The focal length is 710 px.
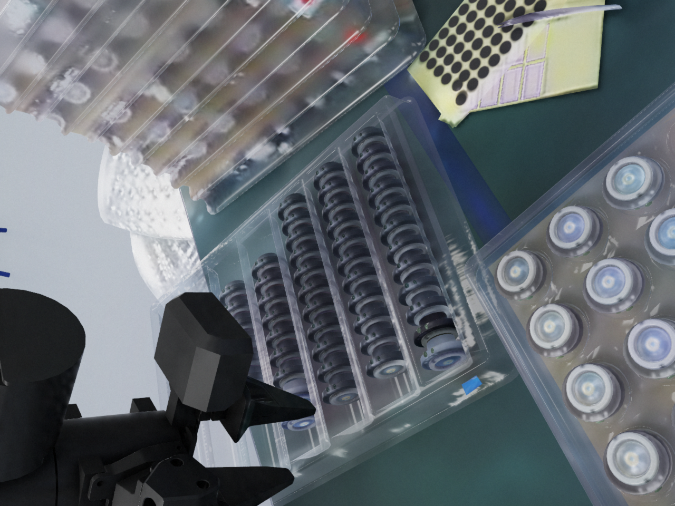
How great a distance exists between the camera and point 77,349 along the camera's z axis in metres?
0.299

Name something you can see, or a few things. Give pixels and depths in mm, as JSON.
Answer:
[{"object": "yellow sticker sheet", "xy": [548, 70], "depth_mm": 578}, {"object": "round flanged component", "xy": [388, 360], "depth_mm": 579}]

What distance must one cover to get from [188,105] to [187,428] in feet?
1.431

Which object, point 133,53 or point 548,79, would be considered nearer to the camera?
point 548,79

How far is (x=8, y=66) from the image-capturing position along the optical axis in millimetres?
656

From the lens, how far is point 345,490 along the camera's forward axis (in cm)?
62.1

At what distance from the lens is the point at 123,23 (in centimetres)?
63.0

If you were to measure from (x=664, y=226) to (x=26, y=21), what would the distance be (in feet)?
1.746

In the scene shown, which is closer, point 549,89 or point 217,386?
point 217,386

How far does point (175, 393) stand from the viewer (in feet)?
1.244

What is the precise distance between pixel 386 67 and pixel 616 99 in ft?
0.817

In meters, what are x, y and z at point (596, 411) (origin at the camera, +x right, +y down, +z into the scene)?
(0.160, 0.098, 0.439)

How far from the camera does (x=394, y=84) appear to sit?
27.81 inches

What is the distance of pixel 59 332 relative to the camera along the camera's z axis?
303 mm

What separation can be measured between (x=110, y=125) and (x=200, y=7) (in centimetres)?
17.8

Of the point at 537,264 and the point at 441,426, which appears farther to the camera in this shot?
the point at 441,426

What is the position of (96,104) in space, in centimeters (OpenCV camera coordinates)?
(-24.3, -15.0, 71.6)

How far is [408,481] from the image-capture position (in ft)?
1.893
